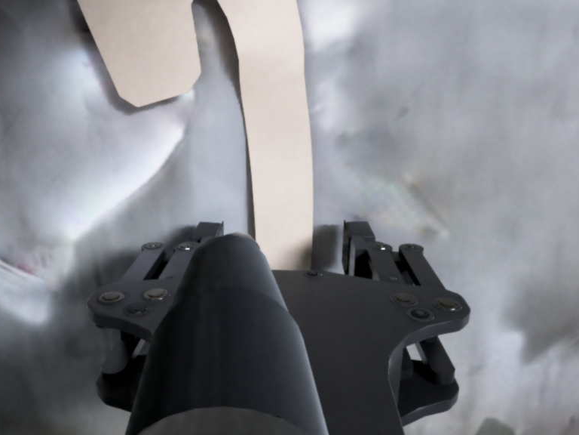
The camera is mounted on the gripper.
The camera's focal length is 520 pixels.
Determine whether the surface at (228,374) is positioned farther from the camera than the surface at (289,282).
Answer:
nope
Determine whether the surface at (147,275) is positioned farther from the camera than the surface at (280,206).
Answer:
nope
Determine whether the surface at (343,399) is positioned farther from the camera than the surface at (114,40).
Answer:
nope
What's the as-the-crow-flies distance from the surface at (147,275) to the surface at (343,399) (cm)? Roughly is fine. Tell me briefly.
Answer:
About 8 cm.
Check: the surface at (451,329) nearer than 20 cm to camera?
Answer:
yep
